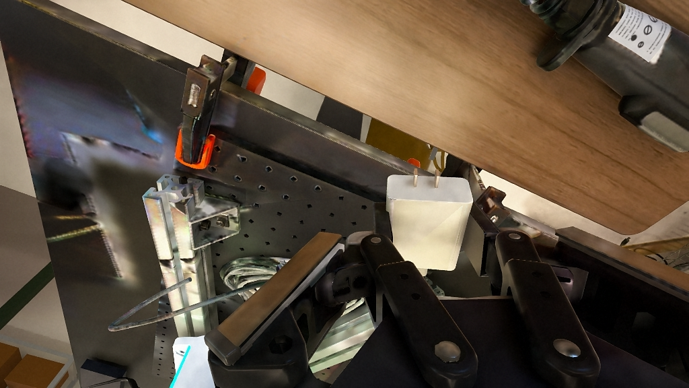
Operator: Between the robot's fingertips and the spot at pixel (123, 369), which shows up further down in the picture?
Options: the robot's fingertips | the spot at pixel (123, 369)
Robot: the spot at pixel (123, 369)
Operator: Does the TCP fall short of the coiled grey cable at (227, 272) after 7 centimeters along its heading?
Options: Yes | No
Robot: Yes
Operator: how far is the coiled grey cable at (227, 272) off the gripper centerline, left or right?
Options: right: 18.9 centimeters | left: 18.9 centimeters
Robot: left: 18.9 centimeters
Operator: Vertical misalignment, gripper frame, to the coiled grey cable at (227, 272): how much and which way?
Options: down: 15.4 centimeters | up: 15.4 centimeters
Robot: down: 15.4 centimeters
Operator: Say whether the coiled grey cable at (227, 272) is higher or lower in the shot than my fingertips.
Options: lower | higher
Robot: lower
